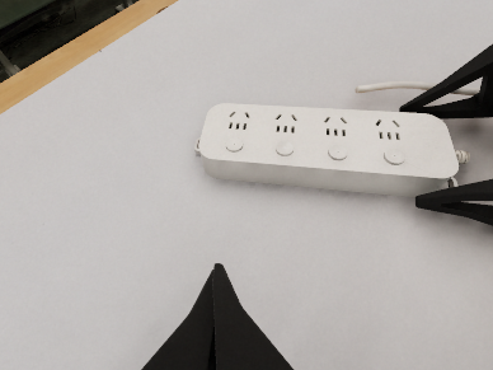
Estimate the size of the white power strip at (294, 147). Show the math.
Actual size ≈ 22.5 cm
Endpoints: (195, 141), (469, 158)
Size in the image = √((469 − 195)² + (158 − 141)²) = 275 px
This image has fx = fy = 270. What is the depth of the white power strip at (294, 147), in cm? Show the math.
Distance = focal length × actual size / size in the image = 270 × 22.5 / 275 = 22.1 cm
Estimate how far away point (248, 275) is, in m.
0.206
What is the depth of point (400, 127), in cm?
22.6
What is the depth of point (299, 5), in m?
0.391
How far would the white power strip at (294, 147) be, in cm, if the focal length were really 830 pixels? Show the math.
Distance = focal length × actual size / size in the image = 830 × 22.5 / 275 = 67.9 cm
